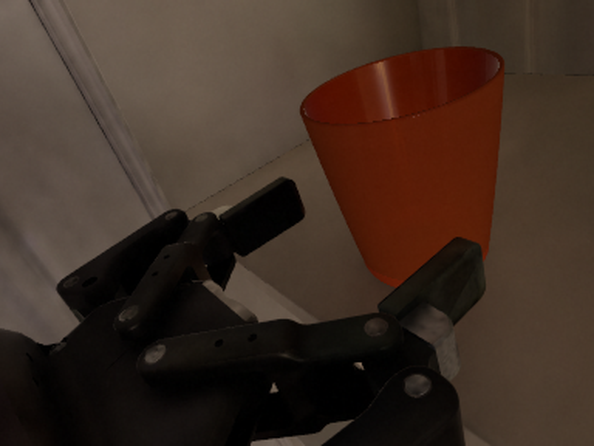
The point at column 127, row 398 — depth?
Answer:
Around 0.12 meters
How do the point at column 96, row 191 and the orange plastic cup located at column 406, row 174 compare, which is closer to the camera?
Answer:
The orange plastic cup located at column 406, row 174
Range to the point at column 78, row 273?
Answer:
Around 0.18 meters
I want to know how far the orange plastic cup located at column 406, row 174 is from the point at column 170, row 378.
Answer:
Around 0.10 meters
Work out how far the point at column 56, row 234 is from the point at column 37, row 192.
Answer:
Around 0.05 meters
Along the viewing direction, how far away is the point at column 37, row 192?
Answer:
Around 0.43 meters
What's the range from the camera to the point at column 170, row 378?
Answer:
Around 0.11 meters
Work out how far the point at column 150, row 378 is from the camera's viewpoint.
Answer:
Around 0.11 meters
